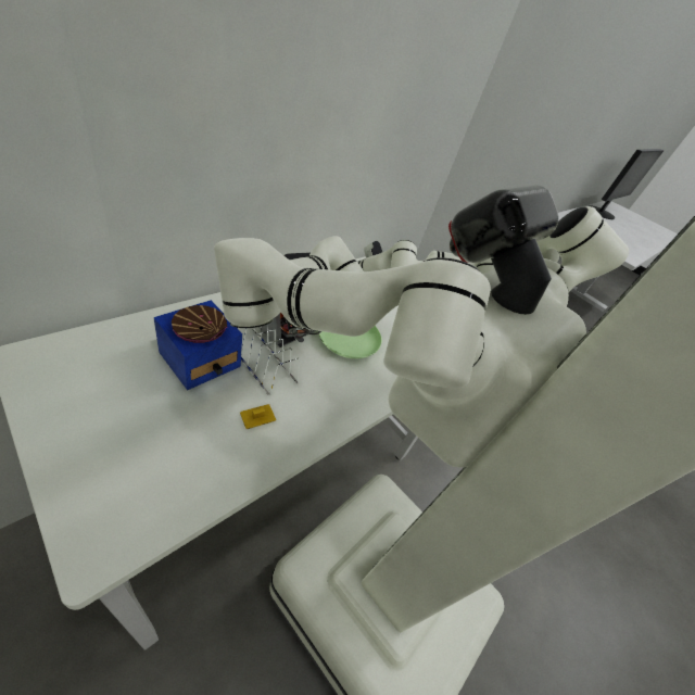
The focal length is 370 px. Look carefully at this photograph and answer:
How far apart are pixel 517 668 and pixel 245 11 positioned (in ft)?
6.469

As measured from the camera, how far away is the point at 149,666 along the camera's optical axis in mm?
1062

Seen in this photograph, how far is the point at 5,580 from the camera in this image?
111.8 cm

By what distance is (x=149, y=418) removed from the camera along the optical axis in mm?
793

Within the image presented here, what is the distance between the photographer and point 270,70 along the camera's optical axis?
2.681ft

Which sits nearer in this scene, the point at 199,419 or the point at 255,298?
the point at 255,298

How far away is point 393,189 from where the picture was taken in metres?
1.339

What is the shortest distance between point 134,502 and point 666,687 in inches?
74.67

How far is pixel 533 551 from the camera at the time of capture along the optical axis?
550mm

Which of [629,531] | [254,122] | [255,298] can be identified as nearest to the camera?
[255,298]

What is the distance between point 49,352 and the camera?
84.9 cm

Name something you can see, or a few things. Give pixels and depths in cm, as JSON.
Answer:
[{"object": "lid", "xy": [266, 413], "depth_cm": 86.6}, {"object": "chest", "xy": [182, 356], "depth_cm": 79.0}, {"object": "striped brown disc", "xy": [188, 312], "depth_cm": 85.8}]

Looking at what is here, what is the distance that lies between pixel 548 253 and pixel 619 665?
1586 mm

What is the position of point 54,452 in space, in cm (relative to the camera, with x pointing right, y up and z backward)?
(-54.8, -19.6, -70.2)

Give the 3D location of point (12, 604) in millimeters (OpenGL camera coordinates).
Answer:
(-970, -744, -1085)

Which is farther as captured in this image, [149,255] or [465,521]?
[149,255]

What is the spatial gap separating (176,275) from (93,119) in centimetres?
39.0

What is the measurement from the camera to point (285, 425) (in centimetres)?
86.0
